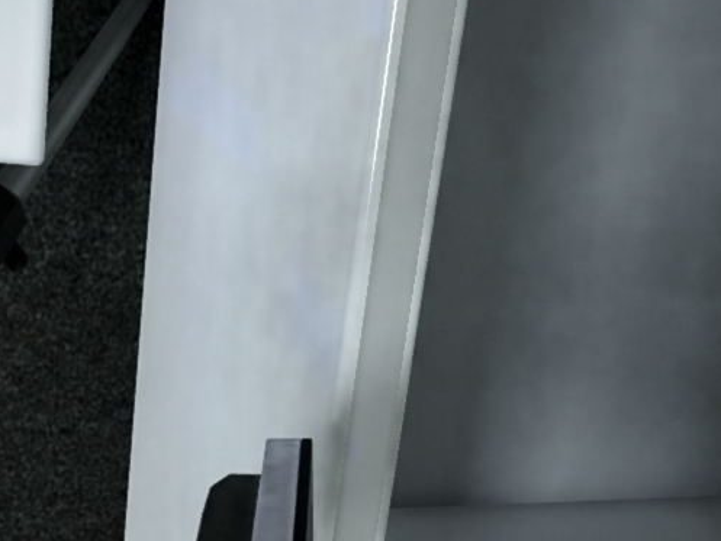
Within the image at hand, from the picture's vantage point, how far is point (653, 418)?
1.264 feet

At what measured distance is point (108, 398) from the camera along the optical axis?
1056 mm

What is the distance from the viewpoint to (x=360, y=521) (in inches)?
7.92

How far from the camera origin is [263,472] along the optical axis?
142 millimetres

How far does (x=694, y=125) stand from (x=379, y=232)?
0.680 ft

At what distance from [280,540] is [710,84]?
275 millimetres

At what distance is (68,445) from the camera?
41.49 inches

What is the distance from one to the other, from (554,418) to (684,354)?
51 mm

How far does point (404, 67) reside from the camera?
0.584 feet

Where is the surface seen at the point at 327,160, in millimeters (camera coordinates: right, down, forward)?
(-6, -19, 196)

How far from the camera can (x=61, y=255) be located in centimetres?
100.7

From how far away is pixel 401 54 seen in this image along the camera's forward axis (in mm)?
176

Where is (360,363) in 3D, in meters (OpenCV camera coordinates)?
(0.000, 0.016, 0.188)

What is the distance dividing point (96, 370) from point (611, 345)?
0.754m

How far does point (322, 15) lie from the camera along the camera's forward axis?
0.200m

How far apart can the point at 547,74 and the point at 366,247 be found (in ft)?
0.563

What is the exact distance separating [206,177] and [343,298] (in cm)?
9.3

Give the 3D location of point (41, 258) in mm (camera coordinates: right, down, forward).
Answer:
(-284, -10, 1001)
